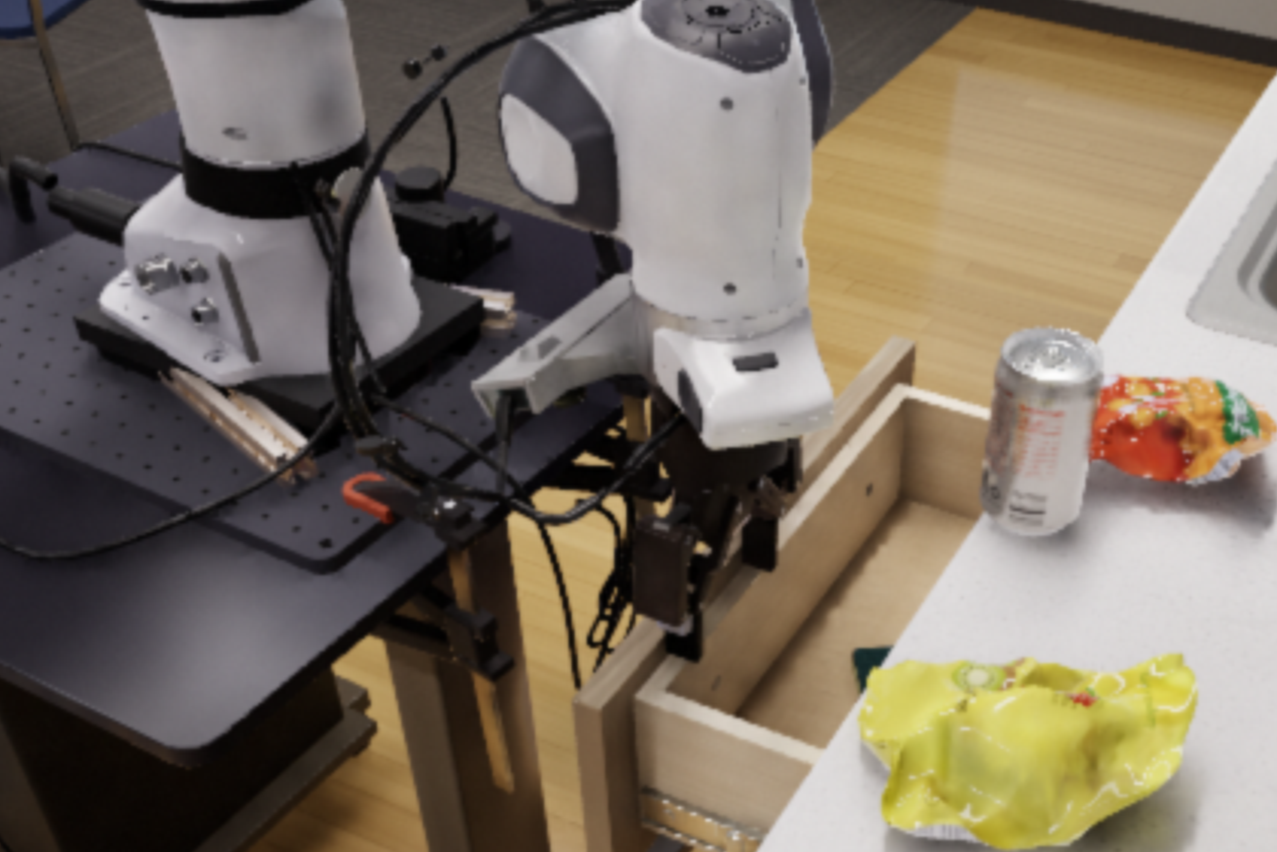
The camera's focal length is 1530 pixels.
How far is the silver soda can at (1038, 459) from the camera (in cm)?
83.1
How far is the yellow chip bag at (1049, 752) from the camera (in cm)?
68.5
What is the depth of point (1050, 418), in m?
0.805
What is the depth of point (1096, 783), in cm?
67.9
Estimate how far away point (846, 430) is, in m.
1.030
